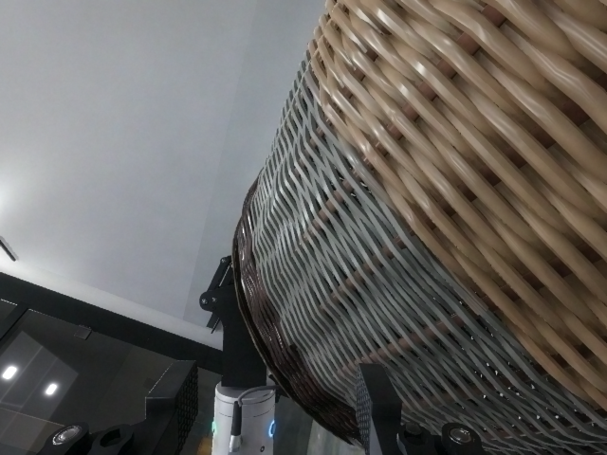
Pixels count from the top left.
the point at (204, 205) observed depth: 96.7 centimeters
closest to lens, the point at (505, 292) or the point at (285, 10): the point at (505, 292)
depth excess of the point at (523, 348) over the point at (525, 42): 3.4 centimeters
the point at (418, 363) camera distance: 14.5 centimeters
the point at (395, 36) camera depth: 11.2 centimeters
